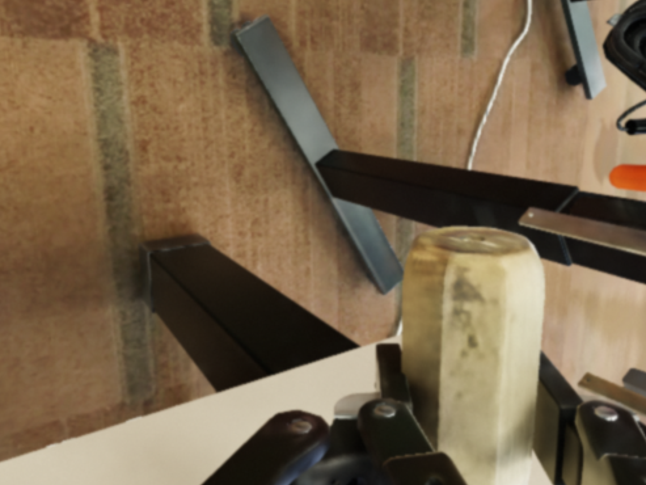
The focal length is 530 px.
**Question:** Which of the point at (x=471, y=59) or the point at (x=433, y=265) is the shorter distance from the camera?
**Answer:** The point at (x=433, y=265)

**Question:** Which of the point at (x=41, y=147) or the point at (x=332, y=129) is the shorter distance from the camera?
**Answer:** The point at (x=41, y=147)

**Question:** Which of the point at (x=244, y=125) or the point at (x=469, y=325) is the shorter distance from the camera?
**Answer:** The point at (x=469, y=325)

**Question:** Distance of the point at (x=324, y=296) from camera < 2000 mm?
**Answer:** Yes

**Question:** what's the real distance the point at (x=433, y=265) to the point at (x=471, y=59)
Report lengths in mm.
**Answer:** 1180 mm

**Question:** What is the Euclidean distance between the point at (x=469, y=325) and the point at (x=41, y=147) in mm?
**Answer:** 821 mm

